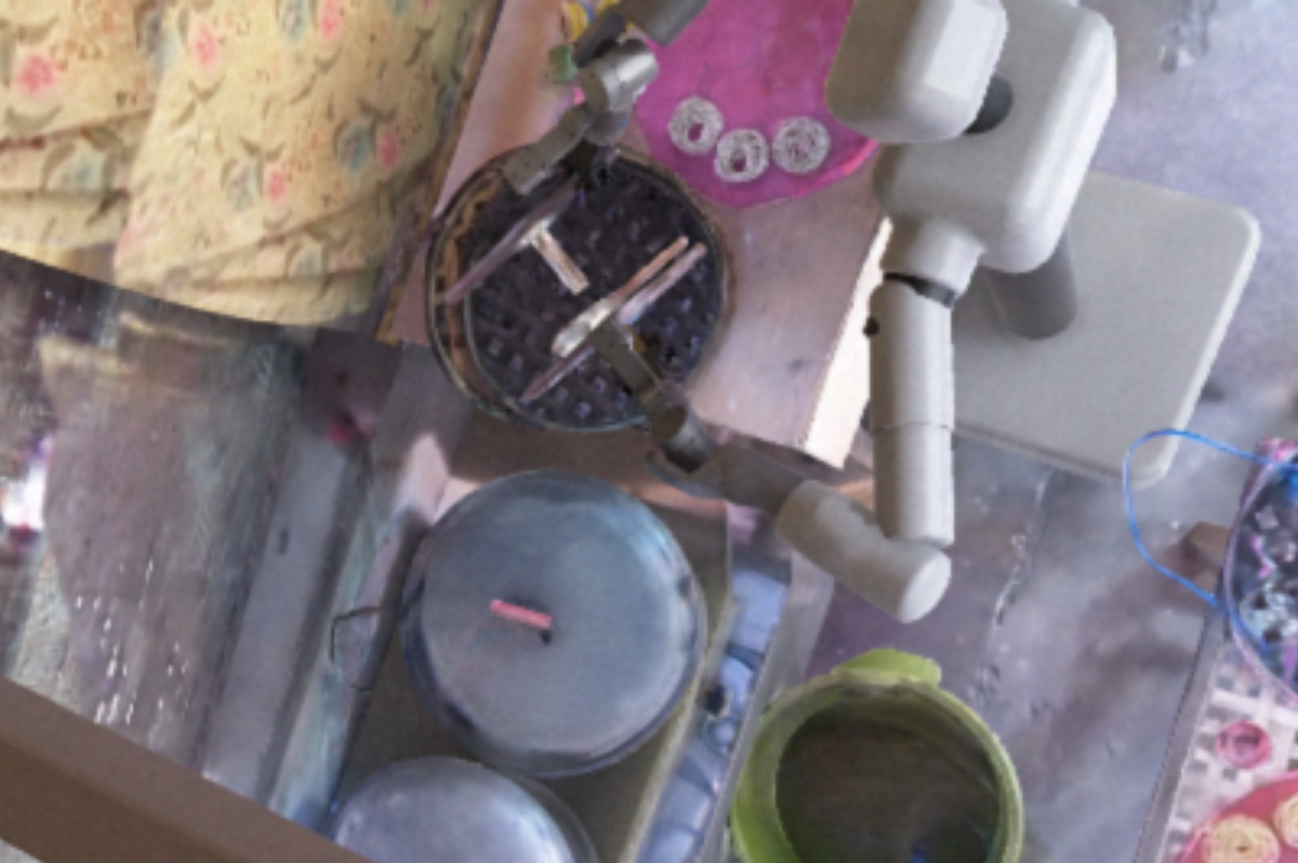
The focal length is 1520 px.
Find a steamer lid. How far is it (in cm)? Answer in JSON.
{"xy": [595, 644], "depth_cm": 227.9}
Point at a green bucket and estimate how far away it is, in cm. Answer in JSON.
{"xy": [926, 793], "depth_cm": 275.6}
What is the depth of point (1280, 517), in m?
1.840
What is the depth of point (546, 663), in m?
2.300
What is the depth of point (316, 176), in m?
2.116
